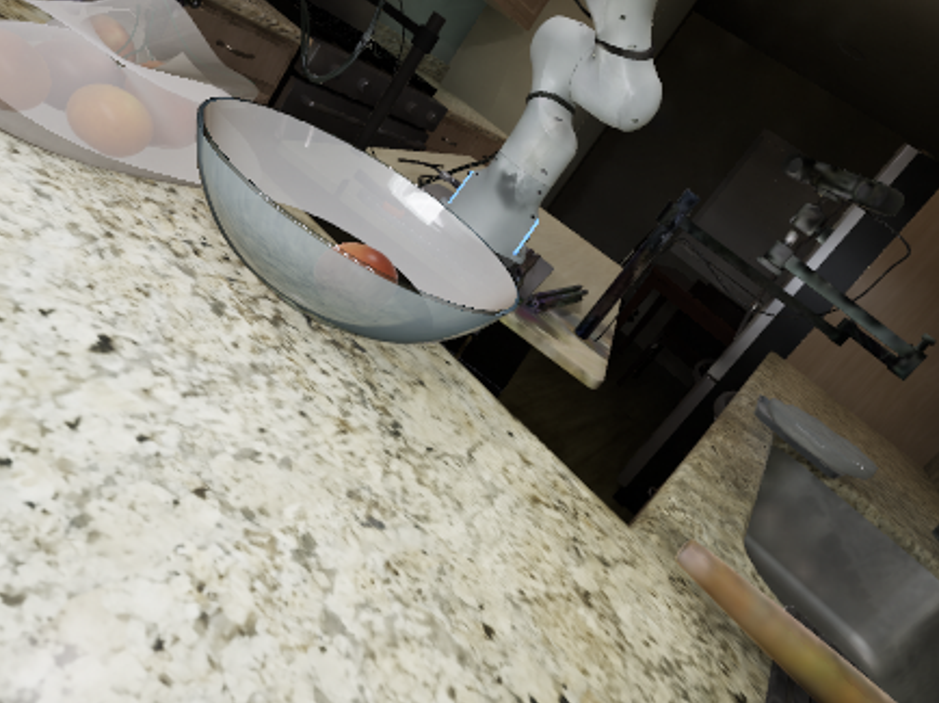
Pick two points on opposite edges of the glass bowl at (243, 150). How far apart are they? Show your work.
Real size ~ 23.4 cm
Edges: (197, 141), (480, 330)
Size in the image = sqrt((480 - 197)**2 + (330 - 141)**2) = 340 px
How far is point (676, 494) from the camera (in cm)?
69.8
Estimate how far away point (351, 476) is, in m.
0.401
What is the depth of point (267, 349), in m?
0.460
